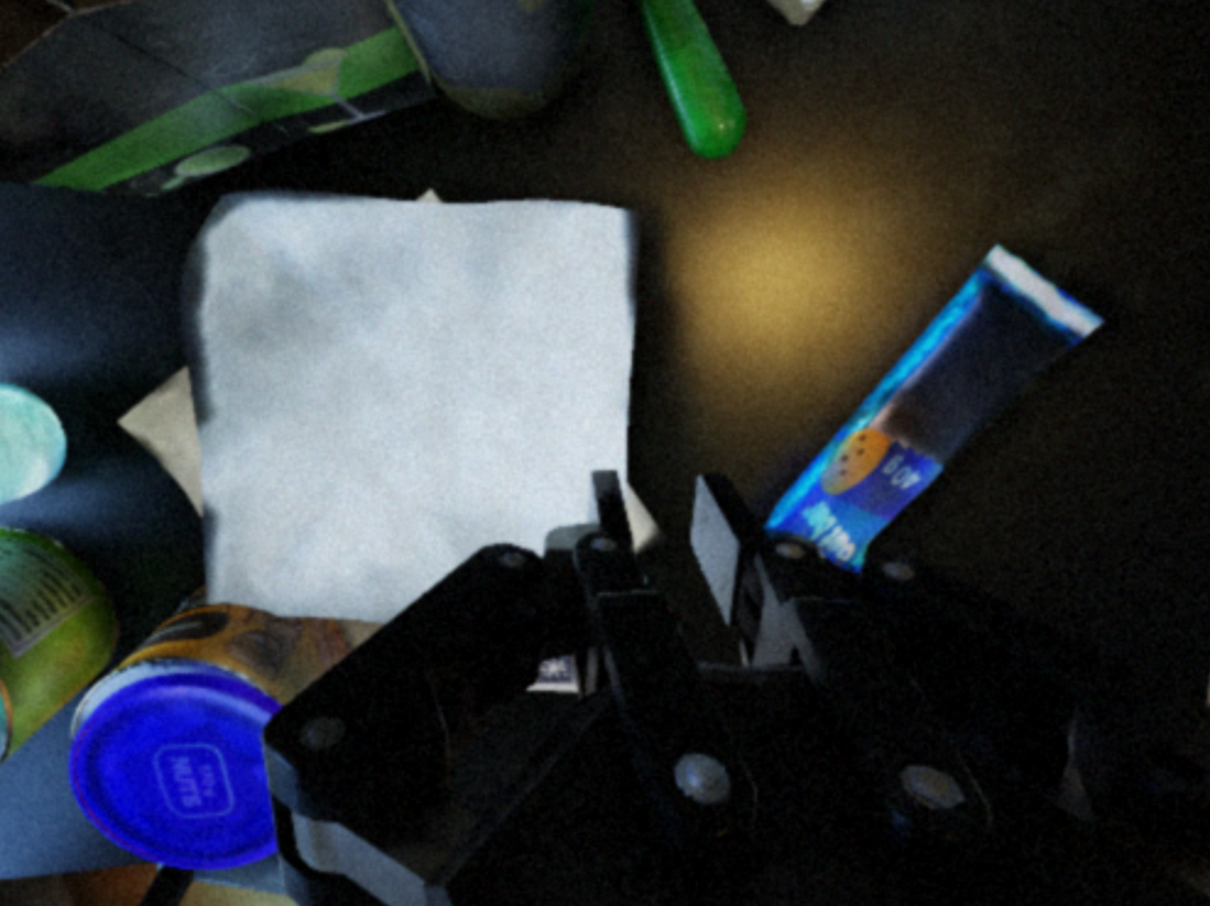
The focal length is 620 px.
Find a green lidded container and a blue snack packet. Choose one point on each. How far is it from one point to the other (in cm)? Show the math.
Green lidded container: at (47, 598), depth ≈ 25.1 cm
Blue snack packet: at (966, 380), depth ≈ 23.3 cm
Gap in the image plane ≈ 36.8 cm
Depth gap = 25.1 - 23.3 = 1.8 cm
Distance = sqrt(gap in the image plane^2 + depth gap^2) = sqrt(36.8^2 + 1.8^2) = 36.8 cm
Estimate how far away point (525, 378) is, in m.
0.24
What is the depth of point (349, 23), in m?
0.15
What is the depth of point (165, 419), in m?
0.26
